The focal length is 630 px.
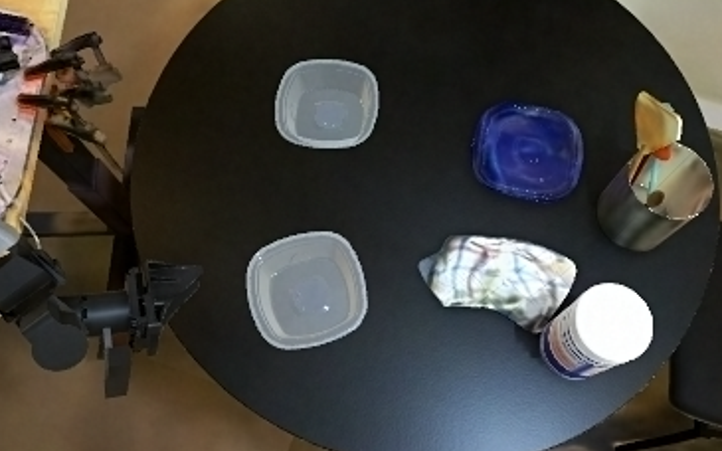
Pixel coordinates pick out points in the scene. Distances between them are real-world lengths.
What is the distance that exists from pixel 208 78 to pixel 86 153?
38.1cm

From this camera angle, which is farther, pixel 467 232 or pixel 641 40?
pixel 641 40

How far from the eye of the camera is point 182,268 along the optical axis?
90.7cm

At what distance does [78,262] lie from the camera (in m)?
1.894

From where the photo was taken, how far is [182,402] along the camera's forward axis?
1.748 meters

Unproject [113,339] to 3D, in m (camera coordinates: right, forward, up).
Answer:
(-0.610, 1.627, -0.281)

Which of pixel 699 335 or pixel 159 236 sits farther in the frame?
pixel 699 335

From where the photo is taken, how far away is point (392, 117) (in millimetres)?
1178

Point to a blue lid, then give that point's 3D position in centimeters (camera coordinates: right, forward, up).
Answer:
[531,165], at (30.7, 112.2, 10.9)

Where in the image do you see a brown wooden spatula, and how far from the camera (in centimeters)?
(649, 135), 89.5 centimeters

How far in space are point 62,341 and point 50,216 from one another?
1091 mm

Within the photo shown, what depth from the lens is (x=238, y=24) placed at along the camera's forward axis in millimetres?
1257

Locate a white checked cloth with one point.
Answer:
[501,264]

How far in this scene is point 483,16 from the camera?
49.41 inches

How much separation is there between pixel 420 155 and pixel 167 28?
4.553 ft

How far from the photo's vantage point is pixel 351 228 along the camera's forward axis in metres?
1.102

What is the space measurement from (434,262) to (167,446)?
103.6 centimetres

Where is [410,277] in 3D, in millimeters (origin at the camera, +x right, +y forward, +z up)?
(85, 1069, -88)

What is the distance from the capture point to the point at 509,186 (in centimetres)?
109.7

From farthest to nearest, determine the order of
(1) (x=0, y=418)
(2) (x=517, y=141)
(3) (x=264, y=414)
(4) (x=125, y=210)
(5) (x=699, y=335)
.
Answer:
(1) (x=0, y=418)
(4) (x=125, y=210)
(5) (x=699, y=335)
(2) (x=517, y=141)
(3) (x=264, y=414)

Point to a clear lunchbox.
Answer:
(293, 279)
